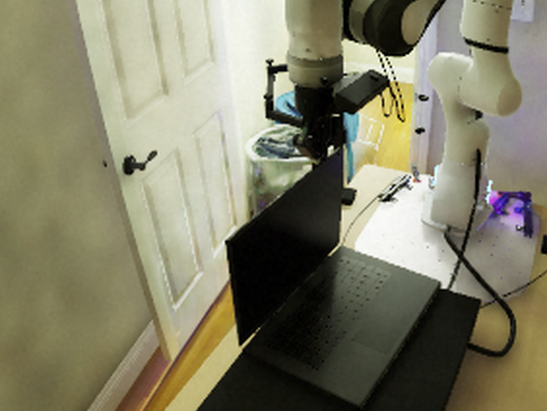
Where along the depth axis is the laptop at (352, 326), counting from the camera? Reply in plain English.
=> About 0.88m.
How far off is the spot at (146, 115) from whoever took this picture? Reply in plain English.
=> Depth: 1.63m.
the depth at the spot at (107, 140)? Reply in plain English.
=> The camera is 1.48m from the spot at (107, 140).
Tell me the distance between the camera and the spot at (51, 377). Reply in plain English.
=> 1.51m from the camera.
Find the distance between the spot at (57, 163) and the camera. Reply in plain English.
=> I'd estimate 1.45m.
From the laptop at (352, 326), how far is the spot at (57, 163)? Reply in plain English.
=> Roughly 1.02m in a straight line.
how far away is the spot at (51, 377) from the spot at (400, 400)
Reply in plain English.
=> Approximately 1.21m.
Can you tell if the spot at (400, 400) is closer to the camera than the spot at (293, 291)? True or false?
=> True
